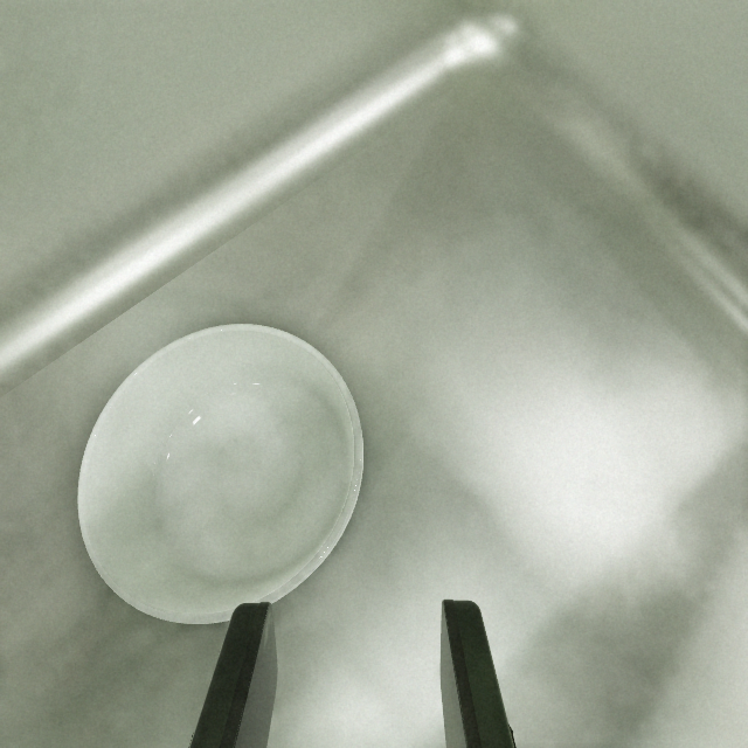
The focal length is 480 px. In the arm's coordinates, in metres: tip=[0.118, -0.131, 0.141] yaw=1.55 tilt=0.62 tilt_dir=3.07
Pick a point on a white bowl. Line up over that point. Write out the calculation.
White bowl: at (246, 407)
Going straight down, the gripper lands at: (357, 547)
Offset right in the image ≈ -0.056 m
Offset up in the image ≈ 0.066 m
Image right, in the arm's axes = (cos(yaw), sin(yaw)) = (cos(1.55), sin(1.55)) = (0.021, 1.000)
Image up, in the arm's axes = (-sin(yaw), cos(yaw)) = (-1.000, 0.021)
Move = offset right × image right + offset up × image up = -0.056 × (0.021, 1.000) + 0.066 × (-1.000, 0.021) = (-0.067, -0.055) m
Target = tip + move = (0.118, -0.131) + (-0.067, -0.055) = (0.051, -0.186) m
Length of the move = √((-0.067)² + (-0.055)²) = 0.087 m
Lined up to begin with (within 0.02 m)? 0.087 ≥ 0.02, so no
